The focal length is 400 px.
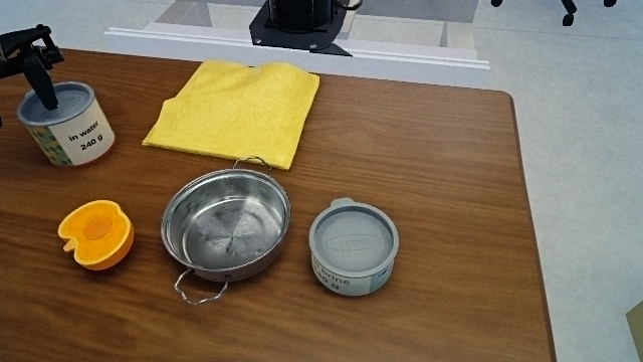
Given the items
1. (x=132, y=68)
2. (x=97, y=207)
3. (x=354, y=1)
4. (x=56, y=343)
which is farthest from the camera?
(x=354, y=1)

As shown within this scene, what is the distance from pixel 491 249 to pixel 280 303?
0.170 metres

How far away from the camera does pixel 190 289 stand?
302mm

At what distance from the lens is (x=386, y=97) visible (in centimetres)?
45.8

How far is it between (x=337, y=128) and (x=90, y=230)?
0.795 feet

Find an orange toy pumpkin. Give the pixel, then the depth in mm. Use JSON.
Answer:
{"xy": [111, 239], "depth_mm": 300}

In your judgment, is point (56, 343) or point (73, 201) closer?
point (56, 343)

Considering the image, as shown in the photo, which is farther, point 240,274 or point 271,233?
point 271,233

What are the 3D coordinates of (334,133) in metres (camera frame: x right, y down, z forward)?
(0.013, -0.049, 0.418)

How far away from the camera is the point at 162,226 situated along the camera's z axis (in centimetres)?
30.3

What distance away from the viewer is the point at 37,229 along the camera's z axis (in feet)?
1.120

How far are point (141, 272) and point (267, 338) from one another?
0.115 m

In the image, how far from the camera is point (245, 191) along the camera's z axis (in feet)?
1.169

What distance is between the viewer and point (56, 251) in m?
0.326

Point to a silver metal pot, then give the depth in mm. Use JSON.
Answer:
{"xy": [253, 223], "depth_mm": 340}

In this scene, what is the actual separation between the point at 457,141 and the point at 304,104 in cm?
16.4

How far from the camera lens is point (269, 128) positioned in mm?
414

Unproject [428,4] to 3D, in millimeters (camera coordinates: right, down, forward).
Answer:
(168, -277, 636)

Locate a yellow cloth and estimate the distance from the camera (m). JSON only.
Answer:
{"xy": [244, 100], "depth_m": 0.434}

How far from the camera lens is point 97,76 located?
19.49 inches
